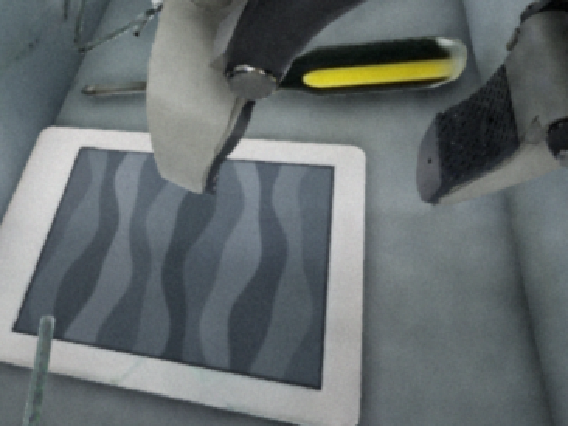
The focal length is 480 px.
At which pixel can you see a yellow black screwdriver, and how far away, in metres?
(365,76), 0.222 metres

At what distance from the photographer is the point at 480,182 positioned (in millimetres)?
119

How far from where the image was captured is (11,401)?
0.601ft

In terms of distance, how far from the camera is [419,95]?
0.237 meters

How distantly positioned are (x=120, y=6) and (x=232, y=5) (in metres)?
0.242

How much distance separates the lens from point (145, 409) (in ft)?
0.597

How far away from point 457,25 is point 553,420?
0.592ft

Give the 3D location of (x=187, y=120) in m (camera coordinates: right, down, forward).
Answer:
(-0.016, -0.016, 0.075)

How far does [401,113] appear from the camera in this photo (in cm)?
23.3

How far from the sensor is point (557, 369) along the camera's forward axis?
177mm

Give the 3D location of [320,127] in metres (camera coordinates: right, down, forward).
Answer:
(0.016, -0.043, 0.231)

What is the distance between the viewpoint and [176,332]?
0.612ft

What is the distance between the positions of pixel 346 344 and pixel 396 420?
0.092 ft

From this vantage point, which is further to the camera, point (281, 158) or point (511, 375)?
point (281, 158)

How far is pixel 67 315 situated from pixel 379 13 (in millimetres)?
220

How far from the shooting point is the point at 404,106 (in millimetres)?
235
